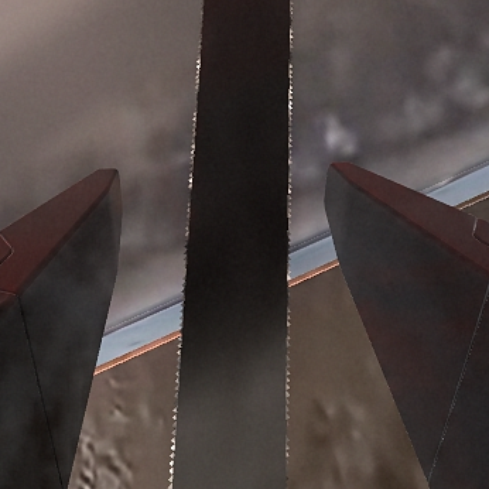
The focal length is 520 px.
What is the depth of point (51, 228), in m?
0.074
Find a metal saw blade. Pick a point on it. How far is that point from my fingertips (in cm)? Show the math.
Where the fingertips would meet: pixel (223, 190), depth ≈ 10.9 cm
Metal saw blade: pixel (233, 212), depth ≈ 11.7 cm
Ahead = object depth - fingertip depth = 11.7 - 10.9 = 0.8 cm
Right of the fingertips ≈ 0.3 cm
Down from the fingertips ≈ 0.5 cm
Straight-line distance = sqrt(ahead^2 + right^2 + down^2) = sqrt(0.8^2 + 0.3^2 + 0.5^2) = 1.0 cm
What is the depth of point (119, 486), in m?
0.270
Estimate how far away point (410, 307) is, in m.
0.075
